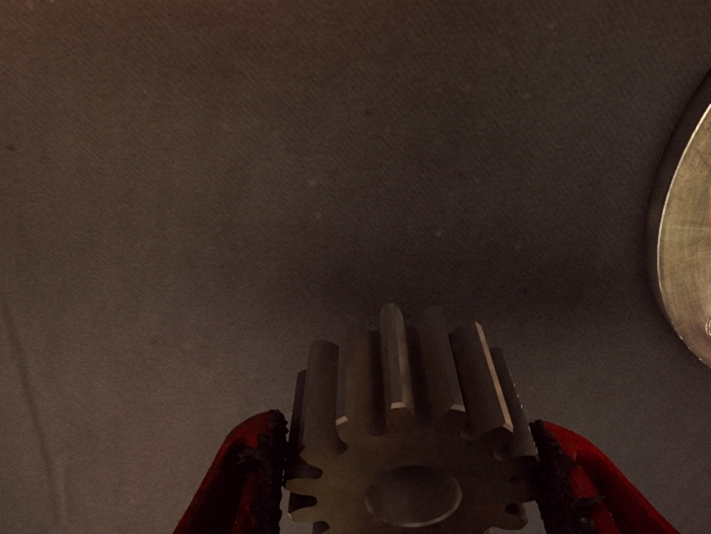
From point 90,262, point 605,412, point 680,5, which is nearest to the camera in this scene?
point 680,5

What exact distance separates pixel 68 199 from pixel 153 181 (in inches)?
0.92

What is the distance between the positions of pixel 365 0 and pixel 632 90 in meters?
0.064

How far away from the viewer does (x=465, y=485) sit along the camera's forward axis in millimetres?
86

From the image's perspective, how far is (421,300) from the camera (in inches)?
6.11

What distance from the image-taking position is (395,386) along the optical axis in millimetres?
80

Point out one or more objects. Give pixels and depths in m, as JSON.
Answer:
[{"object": "silver gear", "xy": [389, 422], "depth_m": 0.079}]

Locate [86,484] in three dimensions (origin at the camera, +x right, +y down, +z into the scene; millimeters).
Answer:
(-99, 80, 200)

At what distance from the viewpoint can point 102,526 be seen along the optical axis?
0.699 feet

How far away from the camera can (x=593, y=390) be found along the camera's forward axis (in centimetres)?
17.3

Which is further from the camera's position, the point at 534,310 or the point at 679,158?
the point at 534,310

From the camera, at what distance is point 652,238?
139 millimetres

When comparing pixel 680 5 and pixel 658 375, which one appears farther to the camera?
pixel 658 375

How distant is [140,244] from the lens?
0.146m

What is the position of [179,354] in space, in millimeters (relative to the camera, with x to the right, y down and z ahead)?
(-54, 27, 167)

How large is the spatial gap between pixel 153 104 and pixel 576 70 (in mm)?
98

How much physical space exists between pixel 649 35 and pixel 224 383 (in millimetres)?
148

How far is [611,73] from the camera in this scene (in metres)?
0.122
